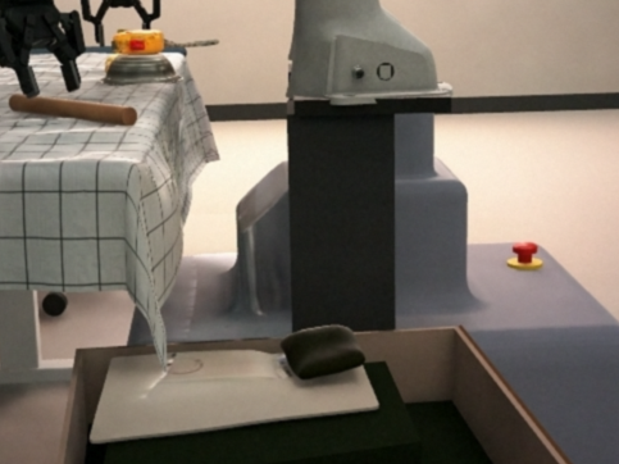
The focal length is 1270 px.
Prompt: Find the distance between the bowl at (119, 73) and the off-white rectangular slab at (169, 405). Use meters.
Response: 0.89

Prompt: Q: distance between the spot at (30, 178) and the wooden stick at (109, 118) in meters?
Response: 0.29

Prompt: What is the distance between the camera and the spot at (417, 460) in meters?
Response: 1.14

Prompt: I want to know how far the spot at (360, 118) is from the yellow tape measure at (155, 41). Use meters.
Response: 0.49

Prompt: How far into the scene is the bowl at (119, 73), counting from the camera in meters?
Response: 1.99

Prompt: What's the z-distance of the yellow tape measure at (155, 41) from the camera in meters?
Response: 2.00

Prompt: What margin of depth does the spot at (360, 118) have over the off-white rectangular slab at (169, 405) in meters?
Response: 0.44

